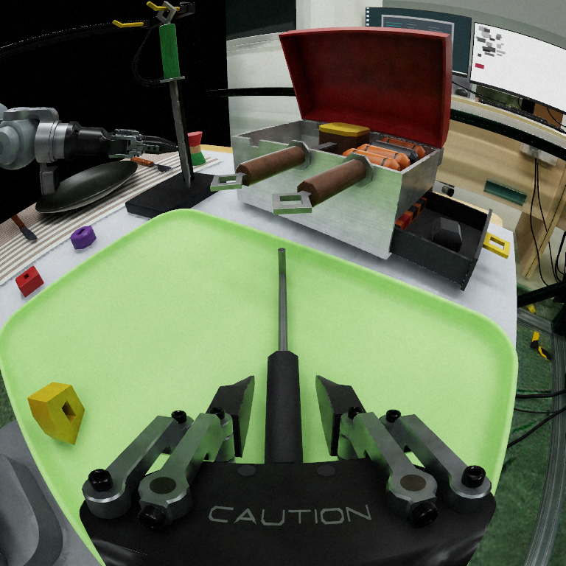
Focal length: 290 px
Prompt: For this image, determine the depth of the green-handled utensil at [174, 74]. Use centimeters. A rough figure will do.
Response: Approx. 25 centimeters.

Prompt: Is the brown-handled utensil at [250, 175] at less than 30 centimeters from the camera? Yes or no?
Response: Yes.

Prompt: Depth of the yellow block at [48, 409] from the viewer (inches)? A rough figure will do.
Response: Approx. 5 inches.

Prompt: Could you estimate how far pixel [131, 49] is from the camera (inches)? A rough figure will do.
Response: Approx. 40 inches.

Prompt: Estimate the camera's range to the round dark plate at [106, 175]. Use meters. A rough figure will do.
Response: Approx. 0.49 meters.

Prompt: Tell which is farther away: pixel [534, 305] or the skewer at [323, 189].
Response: Pixel [534, 305].

